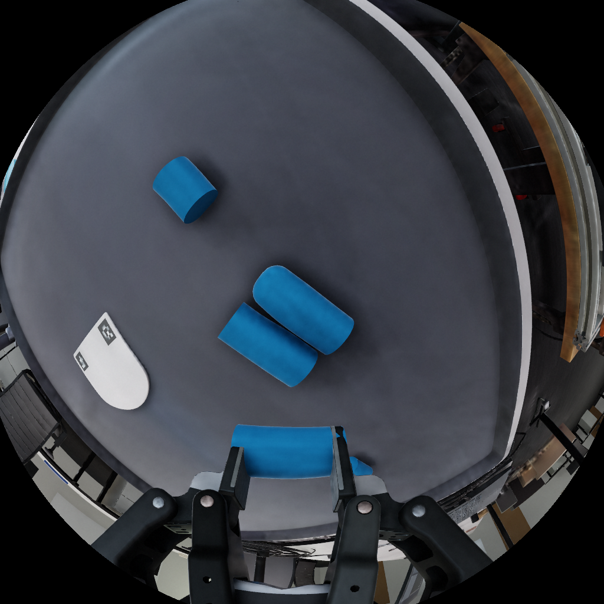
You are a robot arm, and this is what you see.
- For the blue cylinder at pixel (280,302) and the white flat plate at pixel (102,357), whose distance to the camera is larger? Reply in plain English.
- When the blue cylinder at pixel (280,302) and the white flat plate at pixel (102,357) are compared by camera distance, the farther is the white flat plate.
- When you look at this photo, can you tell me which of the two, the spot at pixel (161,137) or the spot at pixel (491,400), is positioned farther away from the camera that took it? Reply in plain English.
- Depth comparison of the spot at pixel (161,137) and the spot at pixel (491,400): the farther is the spot at pixel (491,400).
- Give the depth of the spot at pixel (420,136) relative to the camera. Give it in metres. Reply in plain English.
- The distance between the lens and the spot at pixel (420,136) is 0.106 m.
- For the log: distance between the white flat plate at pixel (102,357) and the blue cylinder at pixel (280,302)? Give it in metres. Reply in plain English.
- Between the white flat plate at pixel (102,357) and the blue cylinder at pixel (280,302), the distance is 0.202 m.
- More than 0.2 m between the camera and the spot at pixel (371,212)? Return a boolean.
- False
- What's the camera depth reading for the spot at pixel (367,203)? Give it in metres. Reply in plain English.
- The camera is separated from the spot at pixel (367,203) by 0.122 m.
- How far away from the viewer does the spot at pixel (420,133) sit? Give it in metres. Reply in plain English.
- The distance between the lens and the spot at pixel (420,133) is 0.105 m.
